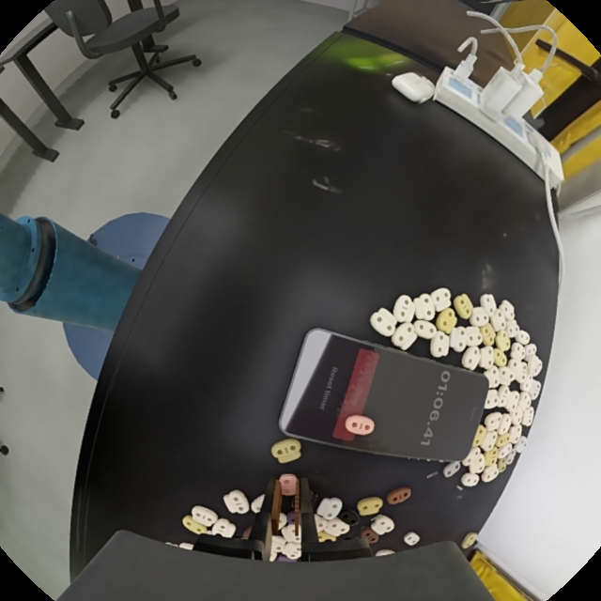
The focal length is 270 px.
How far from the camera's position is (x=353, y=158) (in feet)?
0.681

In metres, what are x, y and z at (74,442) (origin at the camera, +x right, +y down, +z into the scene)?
(-0.985, 0.620, 0.752)

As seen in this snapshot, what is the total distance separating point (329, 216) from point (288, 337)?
0.095m

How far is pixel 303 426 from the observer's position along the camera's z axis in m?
0.161

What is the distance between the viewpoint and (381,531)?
0.499 ft

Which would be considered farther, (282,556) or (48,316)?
(48,316)

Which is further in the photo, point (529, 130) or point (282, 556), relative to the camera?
point (529, 130)

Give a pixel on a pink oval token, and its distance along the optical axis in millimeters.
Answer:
[357,419], 159 millimeters

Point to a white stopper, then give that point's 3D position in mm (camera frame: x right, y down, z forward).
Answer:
(232, 499), at (-48, 141, 150)

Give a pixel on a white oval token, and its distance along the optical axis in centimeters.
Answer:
[407, 331], 17.9 centimeters

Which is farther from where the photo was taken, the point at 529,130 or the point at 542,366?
the point at 529,130

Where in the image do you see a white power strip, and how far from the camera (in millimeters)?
(511, 139), 219 millimeters

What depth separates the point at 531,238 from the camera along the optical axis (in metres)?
0.216

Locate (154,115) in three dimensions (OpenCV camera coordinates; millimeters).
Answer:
(-778, -988, 1036)

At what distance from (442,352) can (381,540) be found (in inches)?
6.71

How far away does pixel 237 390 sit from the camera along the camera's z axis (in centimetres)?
17.0

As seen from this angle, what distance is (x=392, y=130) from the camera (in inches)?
8.61

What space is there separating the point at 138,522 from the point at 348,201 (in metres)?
0.324

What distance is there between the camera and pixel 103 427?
0.154m

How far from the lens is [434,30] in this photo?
0.992 ft

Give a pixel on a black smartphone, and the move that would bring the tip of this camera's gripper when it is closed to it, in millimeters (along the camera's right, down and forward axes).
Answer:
[375, 379], offset (57, -63, 31)

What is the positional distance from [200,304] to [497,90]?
383 mm

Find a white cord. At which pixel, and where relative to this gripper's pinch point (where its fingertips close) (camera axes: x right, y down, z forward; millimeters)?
(554, 226), offset (308, -204, 68)
